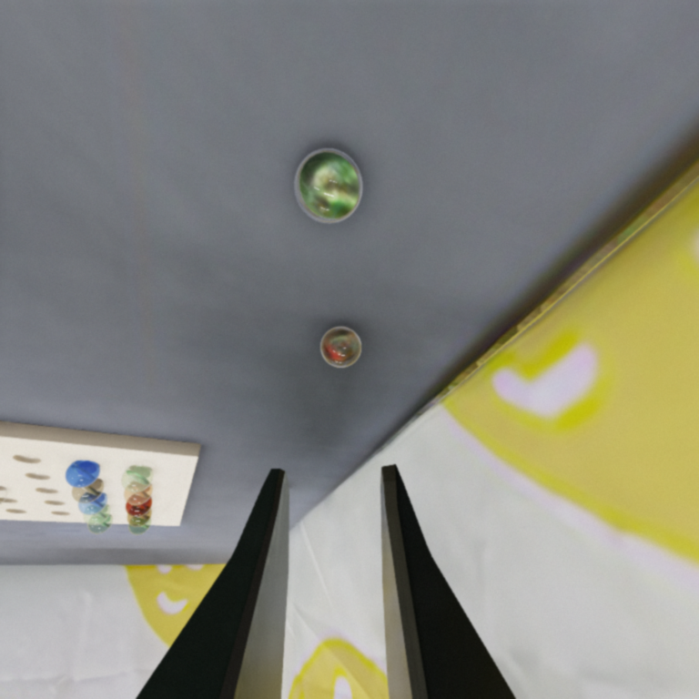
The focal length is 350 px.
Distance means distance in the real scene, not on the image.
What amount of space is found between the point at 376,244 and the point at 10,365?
13.6cm

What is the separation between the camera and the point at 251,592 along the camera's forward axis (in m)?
0.079

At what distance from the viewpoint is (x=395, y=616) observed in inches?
3.31

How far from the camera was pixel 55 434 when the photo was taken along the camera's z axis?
0.160m

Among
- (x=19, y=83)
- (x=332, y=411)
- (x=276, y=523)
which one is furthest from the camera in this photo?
(x=332, y=411)

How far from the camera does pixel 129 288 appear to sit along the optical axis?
0.102 metres

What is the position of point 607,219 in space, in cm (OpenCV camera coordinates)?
(6.8, -3.4, 9.3)

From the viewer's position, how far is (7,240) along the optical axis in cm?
8.8

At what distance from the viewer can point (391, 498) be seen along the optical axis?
0.098 metres

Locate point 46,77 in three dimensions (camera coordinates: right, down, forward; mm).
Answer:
(-55, -49, 64)

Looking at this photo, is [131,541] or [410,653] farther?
[131,541]

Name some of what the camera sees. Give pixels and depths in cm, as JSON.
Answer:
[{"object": "brown red marble", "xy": [339, 349], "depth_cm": 11.1}, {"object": "blue marble", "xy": [79, 469], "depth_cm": 17.0}, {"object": "green marble", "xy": [333, 173], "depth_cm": 6.8}]

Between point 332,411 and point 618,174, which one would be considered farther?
point 332,411

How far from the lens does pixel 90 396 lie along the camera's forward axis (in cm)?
14.4

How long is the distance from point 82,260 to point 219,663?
99mm

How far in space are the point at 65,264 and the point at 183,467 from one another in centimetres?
12.7

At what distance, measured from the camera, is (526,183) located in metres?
0.084

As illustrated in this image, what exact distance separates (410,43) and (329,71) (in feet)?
0.049
